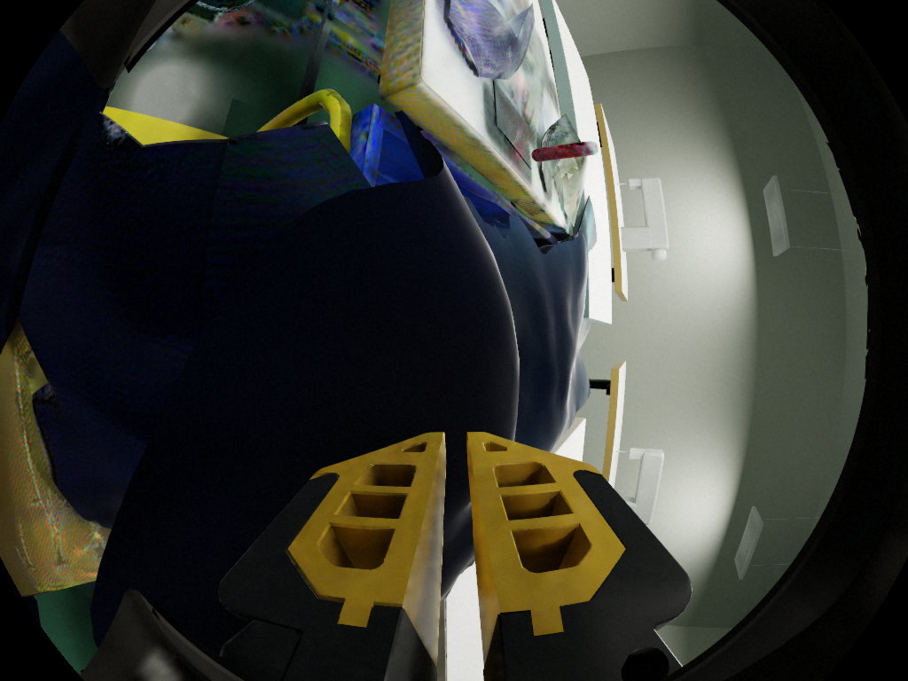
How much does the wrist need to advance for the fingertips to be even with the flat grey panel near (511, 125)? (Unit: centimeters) Counting only the direction the gripper points, the flat grey panel is ahead of the jaw tips by 38.0 cm.
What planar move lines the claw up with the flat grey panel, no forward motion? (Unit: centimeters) Centering the claw on the flat grey panel means moving it 7.1 cm right and 13.1 cm up.
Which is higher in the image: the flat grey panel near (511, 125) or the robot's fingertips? The flat grey panel near (511, 125) is higher in the image.
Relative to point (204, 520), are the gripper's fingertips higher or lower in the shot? The gripper's fingertips are higher in the shot.
